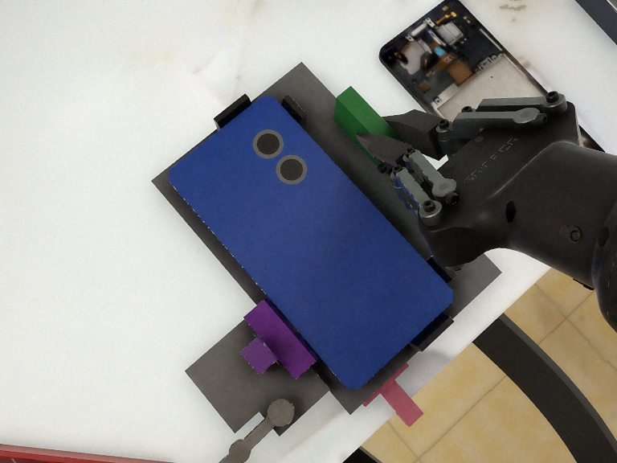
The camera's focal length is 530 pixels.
Which of the black chair seen at 524,366 and the pink t-shaped block seen at 405,404 is at the greater distance from the camera?
the black chair

I want to know how far the blue phone cover seen at 296,189 is from the camera.
about 0.324 m

When you look at this picture and think about how far things are from the camera, which would you say is nearer, the purple block seen at 259,363 or the spot at pixel 580,415?
the purple block seen at 259,363

Which is at a greater distance from the camera, the spot at pixel 561,155 or the spot at pixel 256,156?
the spot at pixel 256,156

Depth to the spot at pixel 425,291, please.
about 0.312 m

depth of the spot at pixel 353,342
about 0.305 m

